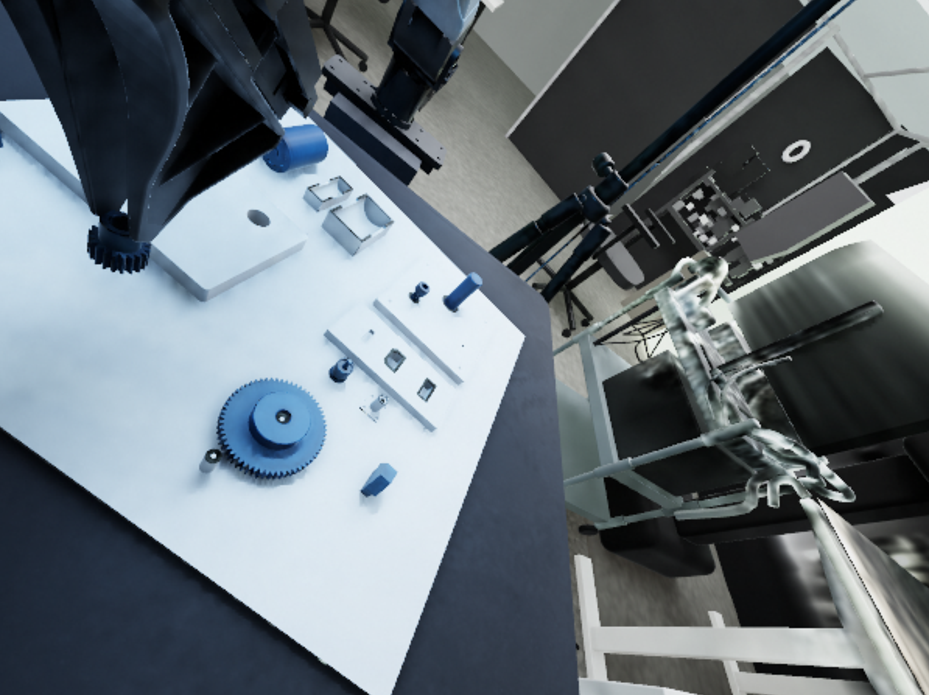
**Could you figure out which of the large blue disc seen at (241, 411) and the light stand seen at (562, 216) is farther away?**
The light stand

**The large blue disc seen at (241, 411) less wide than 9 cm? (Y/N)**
Y

